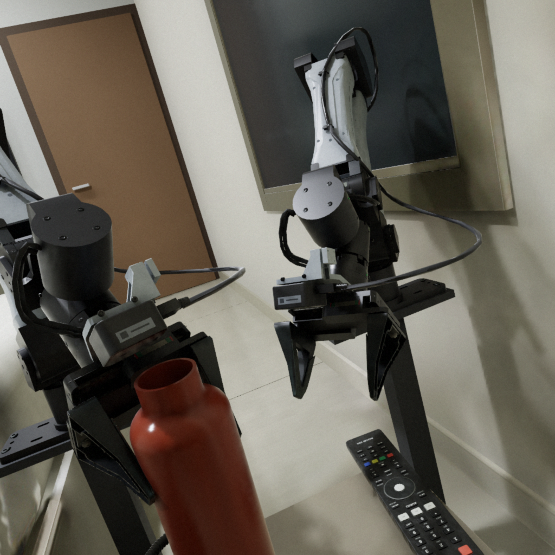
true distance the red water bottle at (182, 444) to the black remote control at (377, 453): 318mm
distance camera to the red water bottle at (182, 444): 285mm
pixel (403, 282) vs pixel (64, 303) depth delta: 592mm
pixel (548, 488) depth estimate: 745mm
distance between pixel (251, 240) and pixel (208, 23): 963mm
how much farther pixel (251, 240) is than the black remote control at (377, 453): 1706mm
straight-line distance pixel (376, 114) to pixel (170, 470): 755mm
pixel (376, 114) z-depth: 847mm
